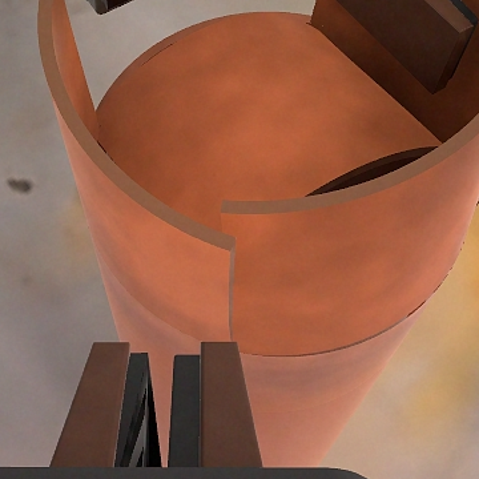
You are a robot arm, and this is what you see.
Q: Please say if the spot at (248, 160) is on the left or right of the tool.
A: right
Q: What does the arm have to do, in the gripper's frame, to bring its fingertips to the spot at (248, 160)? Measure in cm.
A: 1.6 cm right, 1.1 cm down and 12.1 cm forward
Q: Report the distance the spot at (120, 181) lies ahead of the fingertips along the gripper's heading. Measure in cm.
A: around 6.8 cm
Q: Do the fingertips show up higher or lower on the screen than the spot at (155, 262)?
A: lower
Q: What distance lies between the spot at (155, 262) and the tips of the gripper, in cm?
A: around 8.2 cm
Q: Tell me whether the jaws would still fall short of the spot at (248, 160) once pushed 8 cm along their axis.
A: yep
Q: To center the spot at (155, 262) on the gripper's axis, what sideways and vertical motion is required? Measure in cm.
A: 0.6 cm left and 1.9 cm down
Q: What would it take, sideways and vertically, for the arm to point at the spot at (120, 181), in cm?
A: 1.2 cm left and 0.5 cm up
